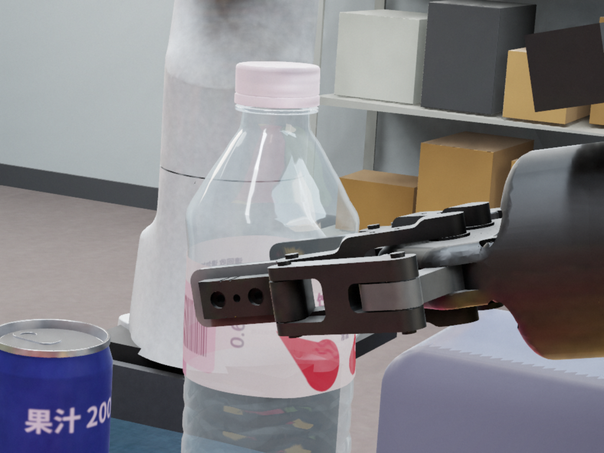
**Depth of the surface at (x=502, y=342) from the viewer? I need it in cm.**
116.9 cm from the camera.

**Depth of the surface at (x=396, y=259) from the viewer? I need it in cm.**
50.4 cm from the camera.

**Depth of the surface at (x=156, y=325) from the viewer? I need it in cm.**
115.0 cm from the camera.

